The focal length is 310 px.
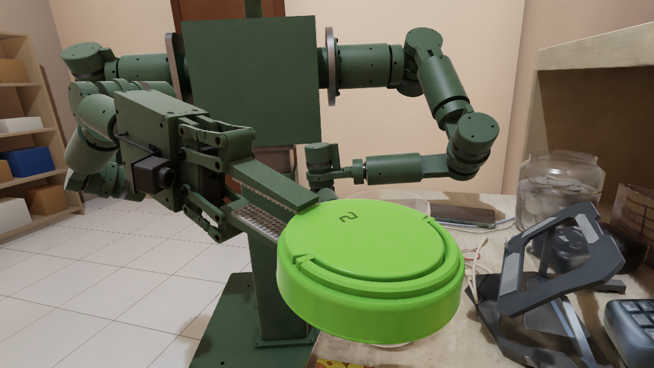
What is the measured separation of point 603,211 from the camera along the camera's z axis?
62.0 centimetres

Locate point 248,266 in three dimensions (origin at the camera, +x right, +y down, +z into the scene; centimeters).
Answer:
(-50.3, 52.4, 200.9)

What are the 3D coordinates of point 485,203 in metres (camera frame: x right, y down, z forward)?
(0.348, 0.043, 0.690)

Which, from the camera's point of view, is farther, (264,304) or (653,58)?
(264,304)

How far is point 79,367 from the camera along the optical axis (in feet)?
4.345

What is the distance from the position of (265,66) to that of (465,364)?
0.669 metres

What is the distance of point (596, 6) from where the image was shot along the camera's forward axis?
104.3 cm

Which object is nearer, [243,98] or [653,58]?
[653,58]

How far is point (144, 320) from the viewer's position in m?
1.576

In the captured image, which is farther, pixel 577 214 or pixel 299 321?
pixel 299 321

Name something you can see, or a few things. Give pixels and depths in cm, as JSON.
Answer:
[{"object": "gray stand", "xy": [536, 337], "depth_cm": 31.8}, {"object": "black phone", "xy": [451, 215], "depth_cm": 61.2}, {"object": "white cable", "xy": [471, 275], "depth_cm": 43.1}]

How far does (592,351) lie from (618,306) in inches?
2.42

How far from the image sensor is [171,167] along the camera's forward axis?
274 mm

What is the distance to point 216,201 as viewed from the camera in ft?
0.980

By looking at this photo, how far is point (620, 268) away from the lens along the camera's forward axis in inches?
9.89

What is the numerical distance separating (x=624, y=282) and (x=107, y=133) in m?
0.651

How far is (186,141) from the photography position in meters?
0.264

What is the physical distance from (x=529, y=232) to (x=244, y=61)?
0.645 meters
